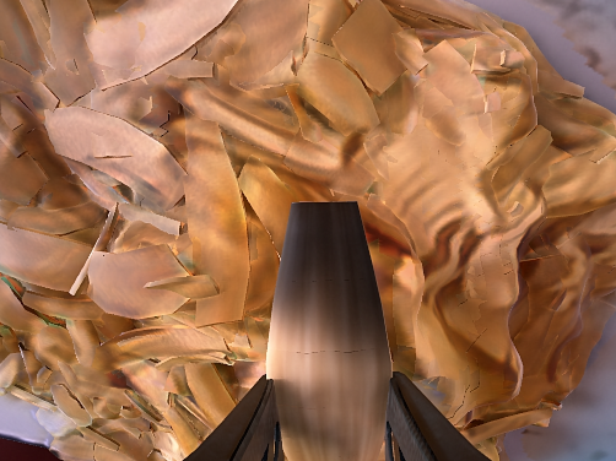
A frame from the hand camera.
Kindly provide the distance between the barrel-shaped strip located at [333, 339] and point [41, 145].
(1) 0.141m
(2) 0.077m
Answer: 1
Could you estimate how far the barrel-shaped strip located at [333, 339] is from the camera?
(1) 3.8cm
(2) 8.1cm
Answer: 2
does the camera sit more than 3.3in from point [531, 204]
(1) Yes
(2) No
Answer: 1
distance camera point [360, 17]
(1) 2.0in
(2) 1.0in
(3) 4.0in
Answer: 3
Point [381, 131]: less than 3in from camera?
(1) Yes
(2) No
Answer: 2
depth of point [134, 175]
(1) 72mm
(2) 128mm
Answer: 2
